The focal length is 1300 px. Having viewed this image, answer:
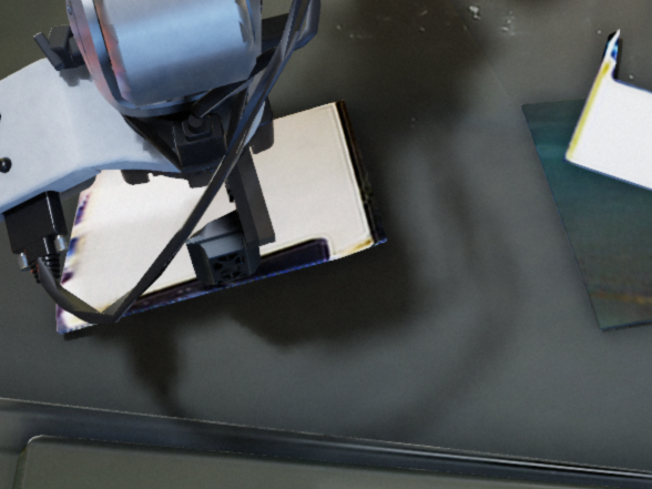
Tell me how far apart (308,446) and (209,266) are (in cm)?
8.8

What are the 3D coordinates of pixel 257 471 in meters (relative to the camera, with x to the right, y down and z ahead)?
(-0.028, 0.094, 0.541)

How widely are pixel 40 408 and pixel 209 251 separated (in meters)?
0.116

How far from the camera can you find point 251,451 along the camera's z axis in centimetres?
55.0

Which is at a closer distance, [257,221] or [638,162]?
[257,221]

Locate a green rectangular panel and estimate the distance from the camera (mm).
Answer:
(617, 235), 584 mm

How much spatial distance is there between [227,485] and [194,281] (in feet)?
0.320

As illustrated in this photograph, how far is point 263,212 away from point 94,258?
12.5 cm

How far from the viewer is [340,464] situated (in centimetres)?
54.0

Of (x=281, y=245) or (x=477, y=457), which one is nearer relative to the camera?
(x=477, y=457)

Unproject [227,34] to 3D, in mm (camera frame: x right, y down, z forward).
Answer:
(-30, -64, 398)

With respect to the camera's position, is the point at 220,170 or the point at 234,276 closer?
the point at 220,170

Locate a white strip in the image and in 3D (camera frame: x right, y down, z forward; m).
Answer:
[629,134], at (0.139, -0.050, 0.593)

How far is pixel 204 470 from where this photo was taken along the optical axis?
21.35 inches

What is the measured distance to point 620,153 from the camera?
591 millimetres

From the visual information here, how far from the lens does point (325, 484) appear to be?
0.537m

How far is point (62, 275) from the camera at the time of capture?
595mm

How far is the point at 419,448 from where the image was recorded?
54.6 centimetres

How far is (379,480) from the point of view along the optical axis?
1.757 feet
